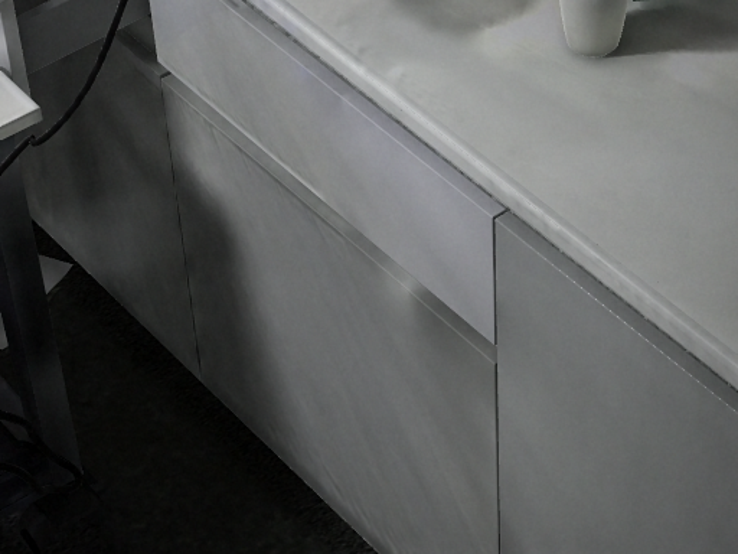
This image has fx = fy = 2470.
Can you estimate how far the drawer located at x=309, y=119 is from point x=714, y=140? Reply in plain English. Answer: Around 0.46 m, point to point.
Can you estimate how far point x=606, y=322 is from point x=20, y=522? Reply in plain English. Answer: Around 1.13 m, point to point.
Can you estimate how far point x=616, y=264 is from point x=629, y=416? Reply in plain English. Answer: Around 0.18 m, point to point.
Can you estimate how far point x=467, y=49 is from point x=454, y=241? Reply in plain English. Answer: Around 0.19 m, point to point.
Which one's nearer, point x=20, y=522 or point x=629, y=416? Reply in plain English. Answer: Closer: point x=629, y=416
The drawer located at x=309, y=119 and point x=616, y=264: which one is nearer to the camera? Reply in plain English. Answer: Point x=616, y=264, by the look of it.
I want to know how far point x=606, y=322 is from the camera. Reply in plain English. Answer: Somewhere near 2.26 m.
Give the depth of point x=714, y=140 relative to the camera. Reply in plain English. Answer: 2.31 m from the camera.
